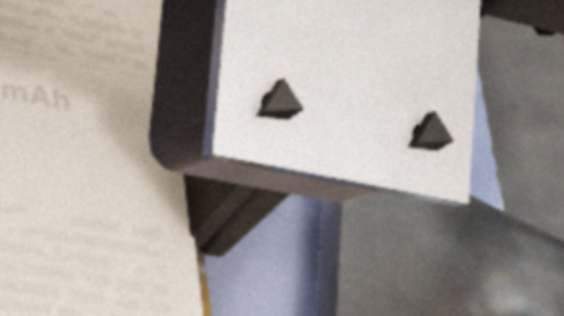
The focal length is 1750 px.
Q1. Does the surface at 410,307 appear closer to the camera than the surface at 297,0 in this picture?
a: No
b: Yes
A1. a

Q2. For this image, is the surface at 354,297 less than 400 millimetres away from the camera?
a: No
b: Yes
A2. b

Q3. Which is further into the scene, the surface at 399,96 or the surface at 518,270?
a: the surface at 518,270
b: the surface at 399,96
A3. a

